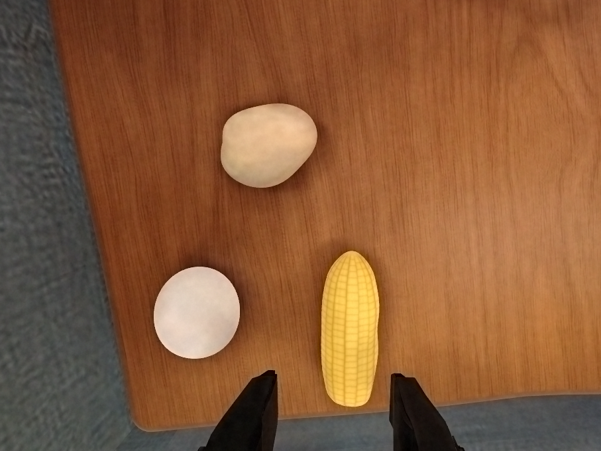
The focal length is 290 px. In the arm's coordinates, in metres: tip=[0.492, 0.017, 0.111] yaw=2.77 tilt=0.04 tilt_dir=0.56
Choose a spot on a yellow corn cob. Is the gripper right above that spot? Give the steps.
Yellow corn cob: at (345, 333)
Going straight down, the gripper lands at: (334, 373)
Gap right in the image ≈ 0.006 m
Gap up in the image ≈ 0.024 m
Image right, in the arm's axes = (cos(yaw), sin(yaw)) = (cos(2.77), sin(2.77)) = (-0.932, 0.363)
Image up, in the arm's axes = (-sin(yaw), cos(yaw)) = (-0.363, -0.932)
Move = gap right × image right + gap up × image up = 0.006 × (-0.932, 0.363) + 0.024 × (-0.363, -0.932) = (-0.014, -0.020) m
Target = tip + move = (0.492, 0.017) + (-0.014, -0.020) = (0.478, -0.003) m
Distance to move = √((-0.014)² + (-0.020)²) = 0.024 m
Lined up (within 0.02 m)? 0.024 ≥ 0.02, so no
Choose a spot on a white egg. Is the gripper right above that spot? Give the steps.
White egg: at (191, 309)
Going straight down, the gripper lands at: (334, 373)
Gap right in the image ≈ -0.071 m
Gap up in the image ≈ 0.038 m
Image right, in the arm's axes = (cos(yaw), sin(yaw)) = (cos(2.77), sin(2.77)) = (-0.932, 0.363)
Image up, in the arm's axes = (-sin(yaw), cos(yaw)) = (-0.363, -0.932)
Move = gap right × image right + gap up × image up = -0.071 × (-0.932, 0.363) + 0.038 × (-0.363, -0.932) = (0.052, -0.061) m
Target = tip + move = (0.492, 0.017) + (0.052, -0.061) = (0.544, -0.044) m
Distance to move = √(0.052² + (-0.061)²) = 0.080 m
Lined up (within 0.02 m)? 0.080 ≥ 0.02, so no
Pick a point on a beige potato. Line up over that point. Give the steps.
Beige potato: at (266, 158)
Going straight down, the gripper lands at: (334, 373)
Gap right in the image ≈ -0.034 m
Gap up in the image ≈ 0.113 m
Image right, in the arm's axes = (cos(yaw), sin(yaw)) = (cos(2.77), sin(2.77)) = (-0.932, 0.363)
Image up, in the arm's axes = (-sin(yaw), cos(yaw)) = (-0.363, -0.932)
Move = gap right × image right + gap up × image up = -0.034 × (-0.932, 0.363) + 0.113 × (-0.363, -0.932) = (-0.009, -0.118) m
Target = tip + move = (0.492, 0.017) + (-0.009, -0.118) = (0.483, -0.101) m
Distance to move = √((-0.009)² + (-0.118)²) = 0.118 m
Lined up before the move (within 0.02 m)? 0.118 ≥ 0.02, so no
